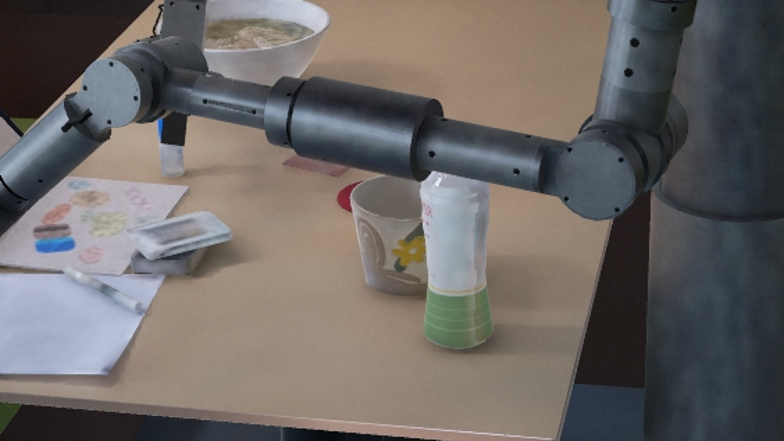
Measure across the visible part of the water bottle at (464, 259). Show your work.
True span ≈ 5.4 cm
Edge pixels: (427, 260), (486, 259)
Apparent span = √((486 - 427)² + (260 - 259)²) = 59 px
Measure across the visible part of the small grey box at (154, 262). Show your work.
True span ≈ 6.9 cm
Edge pixels: (130, 264), (199, 260)
Apparent span = √((199 - 130)² + (264 - 260)²) = 69 px
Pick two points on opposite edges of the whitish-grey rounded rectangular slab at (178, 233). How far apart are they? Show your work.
True span ≈ 9.6 cm
Edge pixels: (133, 245), (223, 223)
Apparent span = √((223 - 133)² + (245 - 223)²) = 93 px
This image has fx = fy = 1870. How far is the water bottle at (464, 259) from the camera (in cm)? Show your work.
Depth = focal length · true span / apparent span = 1870 · 5.4 / 59 = 171.2 cm
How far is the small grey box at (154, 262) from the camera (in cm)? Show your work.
Depth = focal length · true span / apparent span = 1870 · 6.9 / 69 = 187.0 cm
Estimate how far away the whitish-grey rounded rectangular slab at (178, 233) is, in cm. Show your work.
Depth = focal length · true span / apparent span = 1870 · 9.6 / 93 = 193.0 cm
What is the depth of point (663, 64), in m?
1.261
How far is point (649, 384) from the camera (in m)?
1.831
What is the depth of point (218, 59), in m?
2.179
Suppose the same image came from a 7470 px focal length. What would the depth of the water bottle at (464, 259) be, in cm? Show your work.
Depth = focal length · true span / apparent span = 7470 · 5.4 / 59 = 683.7 cm
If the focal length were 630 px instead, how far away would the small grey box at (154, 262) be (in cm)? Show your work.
Depth = focal length · true span / apparent span = 630 · 6.9 / 69 = 63.0 cm
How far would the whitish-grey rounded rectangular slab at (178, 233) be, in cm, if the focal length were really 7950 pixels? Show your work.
Depth = focal length · true span / apparent span = 7950 · 9.6 / 93 = 820.6 cm
